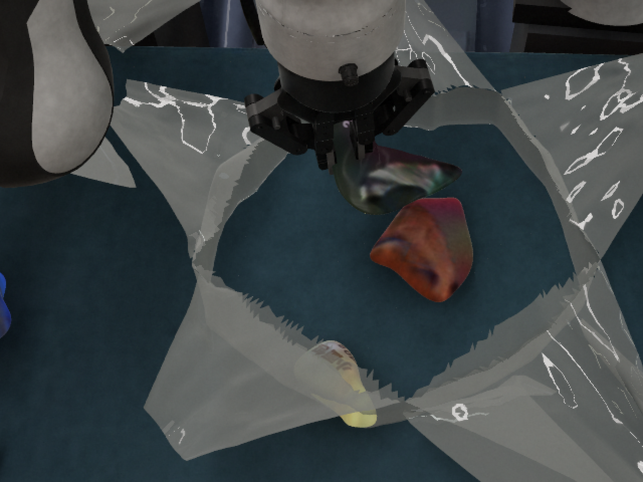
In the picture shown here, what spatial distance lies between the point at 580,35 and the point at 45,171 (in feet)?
1.830

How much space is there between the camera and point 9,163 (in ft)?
1.945

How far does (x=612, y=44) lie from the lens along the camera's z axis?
0.980 meters

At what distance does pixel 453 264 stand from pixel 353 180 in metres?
0.120

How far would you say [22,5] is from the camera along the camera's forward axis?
1.777 feet

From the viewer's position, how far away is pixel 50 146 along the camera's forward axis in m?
0.595

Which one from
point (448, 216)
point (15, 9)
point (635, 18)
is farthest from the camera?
point (635, 18)

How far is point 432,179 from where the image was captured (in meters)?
0.789

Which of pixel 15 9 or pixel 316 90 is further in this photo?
pixel 316 90

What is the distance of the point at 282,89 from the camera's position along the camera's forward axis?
2.298ft

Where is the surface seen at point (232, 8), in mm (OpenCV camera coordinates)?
(-119, -312, 1444)

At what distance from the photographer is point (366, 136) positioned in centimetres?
76.4

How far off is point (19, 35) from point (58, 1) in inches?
1.12

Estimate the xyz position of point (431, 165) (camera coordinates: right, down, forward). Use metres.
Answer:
(0.081, -0.056, 0.794)

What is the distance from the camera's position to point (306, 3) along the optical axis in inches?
22.72

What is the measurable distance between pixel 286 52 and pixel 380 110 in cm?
15.6

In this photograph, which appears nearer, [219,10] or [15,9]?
[15,9]
